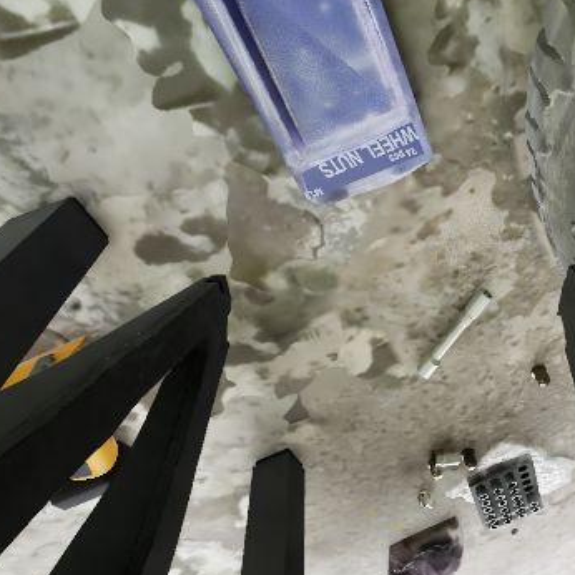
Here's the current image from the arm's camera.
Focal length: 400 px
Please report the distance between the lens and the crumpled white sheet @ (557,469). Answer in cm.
77.4 centimeters
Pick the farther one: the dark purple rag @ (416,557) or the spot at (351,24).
the dark purple rag @ (416,557)
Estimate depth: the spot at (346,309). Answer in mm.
527 millimeters
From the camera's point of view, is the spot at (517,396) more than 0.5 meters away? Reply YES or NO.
YES
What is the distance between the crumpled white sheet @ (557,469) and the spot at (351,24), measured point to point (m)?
0.878 meters
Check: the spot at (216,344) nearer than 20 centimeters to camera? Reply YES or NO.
YES
